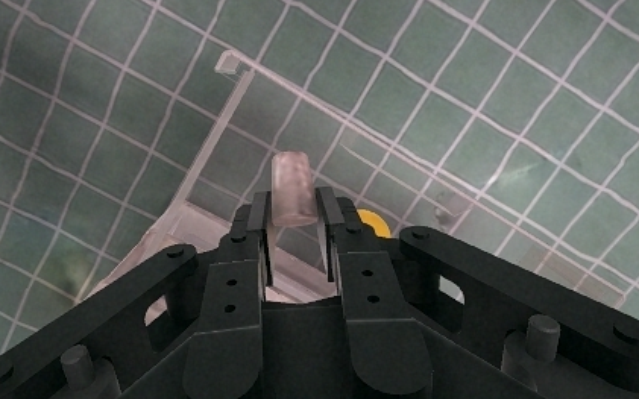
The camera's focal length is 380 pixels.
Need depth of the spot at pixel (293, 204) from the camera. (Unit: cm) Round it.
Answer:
15 centimetres
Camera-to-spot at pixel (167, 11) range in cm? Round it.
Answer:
25 centimetres
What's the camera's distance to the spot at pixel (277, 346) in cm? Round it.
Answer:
8 centimetres
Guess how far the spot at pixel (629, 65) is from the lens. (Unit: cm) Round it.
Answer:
29 centimetres
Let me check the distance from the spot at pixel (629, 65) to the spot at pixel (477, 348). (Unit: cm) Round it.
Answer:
29 centimetres
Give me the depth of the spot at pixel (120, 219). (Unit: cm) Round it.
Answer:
29 centimetres
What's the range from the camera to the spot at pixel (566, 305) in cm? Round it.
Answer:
8 centimetres
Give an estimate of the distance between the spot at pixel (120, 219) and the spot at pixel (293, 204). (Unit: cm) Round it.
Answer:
21 centimetres
